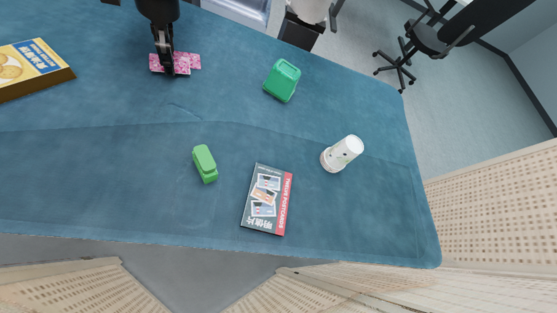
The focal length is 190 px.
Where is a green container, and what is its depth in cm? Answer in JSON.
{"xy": [287, 80], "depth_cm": 51.8}
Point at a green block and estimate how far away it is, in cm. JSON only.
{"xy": [207, 173], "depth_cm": 37.5}
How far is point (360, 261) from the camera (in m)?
0.455
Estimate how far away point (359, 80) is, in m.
0.750
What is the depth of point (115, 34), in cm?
47.2
